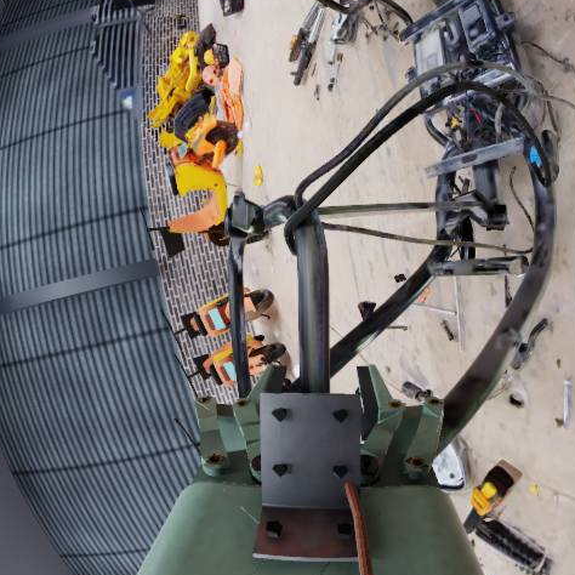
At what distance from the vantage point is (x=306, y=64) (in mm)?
1032

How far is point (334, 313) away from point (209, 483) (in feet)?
4.529

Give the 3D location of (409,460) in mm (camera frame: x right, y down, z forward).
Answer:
(43, 65, 105)

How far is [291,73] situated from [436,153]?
30.91 inches

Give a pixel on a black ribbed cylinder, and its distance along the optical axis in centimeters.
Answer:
[502, 533], 54.9 centimeters

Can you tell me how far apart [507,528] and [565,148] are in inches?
34.83

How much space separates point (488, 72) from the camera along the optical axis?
1.120 ft

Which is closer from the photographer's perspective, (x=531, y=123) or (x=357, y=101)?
(x=531, y=123)

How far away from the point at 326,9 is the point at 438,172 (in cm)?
81.8

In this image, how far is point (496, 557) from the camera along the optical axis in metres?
0.628

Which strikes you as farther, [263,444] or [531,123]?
[531,123]

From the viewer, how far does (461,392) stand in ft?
0.796

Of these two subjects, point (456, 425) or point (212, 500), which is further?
point (456, 425)

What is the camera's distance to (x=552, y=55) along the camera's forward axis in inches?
11.01

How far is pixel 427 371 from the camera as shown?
0.847 metres

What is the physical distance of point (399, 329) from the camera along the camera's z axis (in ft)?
3.099

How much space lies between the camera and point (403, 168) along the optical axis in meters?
0.732

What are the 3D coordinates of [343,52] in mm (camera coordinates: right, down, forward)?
(152, -713, 815)
